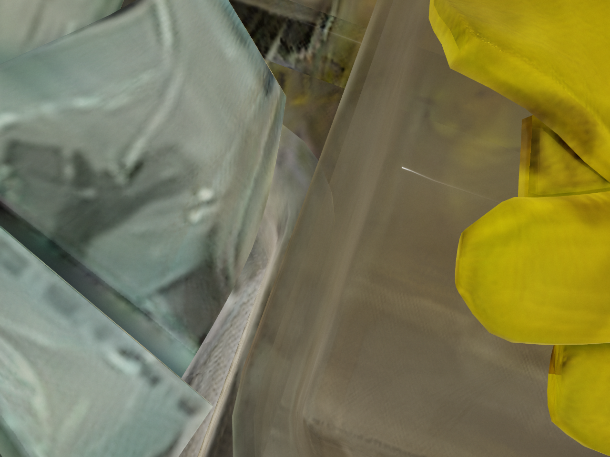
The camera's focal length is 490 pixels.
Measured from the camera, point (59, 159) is 137 mm away.
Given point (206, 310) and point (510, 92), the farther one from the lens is point (206, 310).
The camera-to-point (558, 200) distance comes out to 86 mm.
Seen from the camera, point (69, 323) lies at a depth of 133 mm.
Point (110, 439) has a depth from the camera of 135 mm.
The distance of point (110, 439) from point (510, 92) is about 131 mm.
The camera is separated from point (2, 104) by 129 mm.
